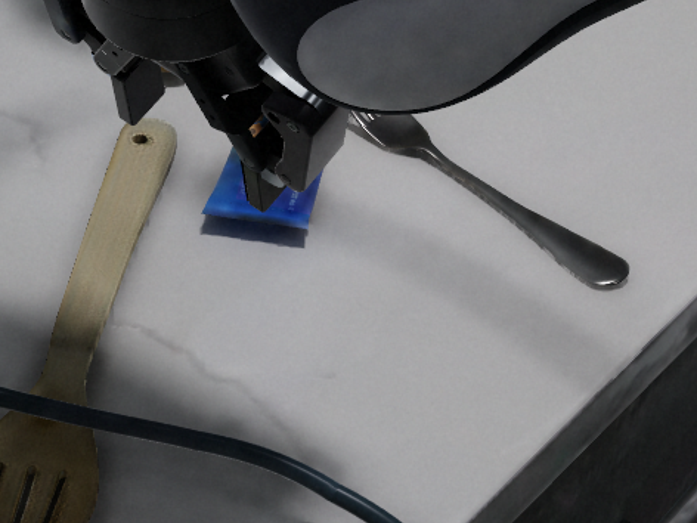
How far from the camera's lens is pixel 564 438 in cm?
128.8

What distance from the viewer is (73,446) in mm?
1245

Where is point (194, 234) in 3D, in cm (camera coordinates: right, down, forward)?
(-7.0, -1.2, 136.5)

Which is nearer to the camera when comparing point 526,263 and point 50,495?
point 50,495

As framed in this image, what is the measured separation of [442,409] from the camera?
128.7 cm

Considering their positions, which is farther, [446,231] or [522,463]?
[446,231]

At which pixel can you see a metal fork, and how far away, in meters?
(403,130), 1.425 meters

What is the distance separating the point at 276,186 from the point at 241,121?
0.060 m

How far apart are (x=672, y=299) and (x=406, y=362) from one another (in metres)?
0.129

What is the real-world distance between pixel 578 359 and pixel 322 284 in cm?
12.0

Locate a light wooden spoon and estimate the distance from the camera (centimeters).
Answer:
(77, 451), 124.3 centimeters

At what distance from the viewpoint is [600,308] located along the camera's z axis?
1.341m

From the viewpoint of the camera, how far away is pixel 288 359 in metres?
1.305

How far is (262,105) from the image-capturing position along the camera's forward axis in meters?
1.111

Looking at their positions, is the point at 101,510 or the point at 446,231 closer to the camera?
the point at 101,510

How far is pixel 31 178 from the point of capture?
4.560 ft

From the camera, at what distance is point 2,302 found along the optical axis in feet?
4.344

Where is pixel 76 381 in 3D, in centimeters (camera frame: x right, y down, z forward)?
(-11.6, 5.1, 127.4)

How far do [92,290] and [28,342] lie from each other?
3.7 centimetres
